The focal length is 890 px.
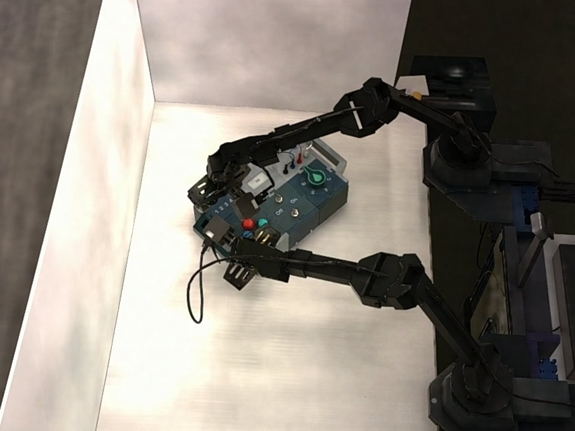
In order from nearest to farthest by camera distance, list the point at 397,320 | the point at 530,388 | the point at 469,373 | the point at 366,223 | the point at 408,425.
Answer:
1. the point at 469,373
2. the point at 530,388
3. the point at 408,425
4. the point at 397,320
5. the point at 366,223

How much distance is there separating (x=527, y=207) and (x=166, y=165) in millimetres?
895

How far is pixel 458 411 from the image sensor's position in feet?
5.723

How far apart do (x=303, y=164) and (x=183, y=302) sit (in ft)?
1.448

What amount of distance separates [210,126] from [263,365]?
2.234 ft

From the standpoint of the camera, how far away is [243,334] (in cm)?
201.9

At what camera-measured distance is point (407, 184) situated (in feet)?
7.351

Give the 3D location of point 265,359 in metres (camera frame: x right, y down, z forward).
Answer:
(-0.048, 0.323, 1.989)

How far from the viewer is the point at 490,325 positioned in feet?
7.563

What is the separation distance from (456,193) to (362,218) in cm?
24.2

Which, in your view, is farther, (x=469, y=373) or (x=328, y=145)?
(x=328, y=145)

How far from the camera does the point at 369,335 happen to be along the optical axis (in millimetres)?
2025

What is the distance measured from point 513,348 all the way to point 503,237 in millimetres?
312

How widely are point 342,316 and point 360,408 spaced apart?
221mm

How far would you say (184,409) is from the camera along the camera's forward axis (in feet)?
6.316

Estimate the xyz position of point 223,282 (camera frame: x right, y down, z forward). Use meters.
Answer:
(-0.151, 0.158, 2.087)

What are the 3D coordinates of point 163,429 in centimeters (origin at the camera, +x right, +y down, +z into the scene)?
(-26.6, 46.0, 190.0)

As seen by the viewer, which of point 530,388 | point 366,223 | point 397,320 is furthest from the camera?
point 366,223

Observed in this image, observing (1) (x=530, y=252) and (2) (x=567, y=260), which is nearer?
(1) (x=530, y=252)

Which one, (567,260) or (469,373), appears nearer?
(469,373)

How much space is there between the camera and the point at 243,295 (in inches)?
81.52

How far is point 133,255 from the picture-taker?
83.45 inches

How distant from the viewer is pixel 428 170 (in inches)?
83.25
